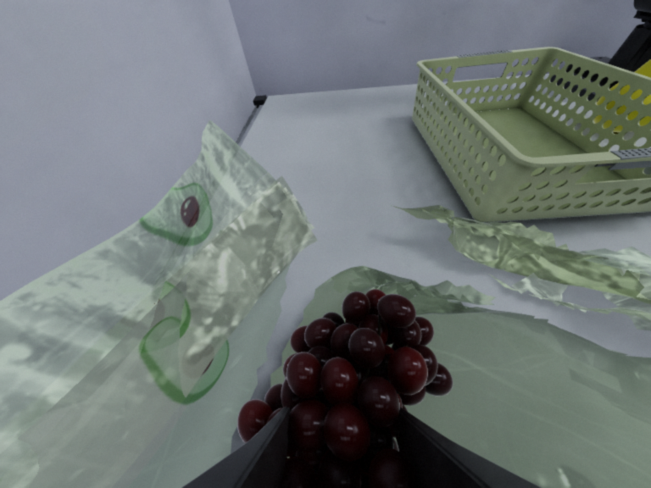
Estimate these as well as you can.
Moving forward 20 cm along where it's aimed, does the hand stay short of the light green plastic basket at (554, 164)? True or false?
false

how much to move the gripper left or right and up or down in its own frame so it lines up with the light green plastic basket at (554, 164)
162 mm right / 118 mm up

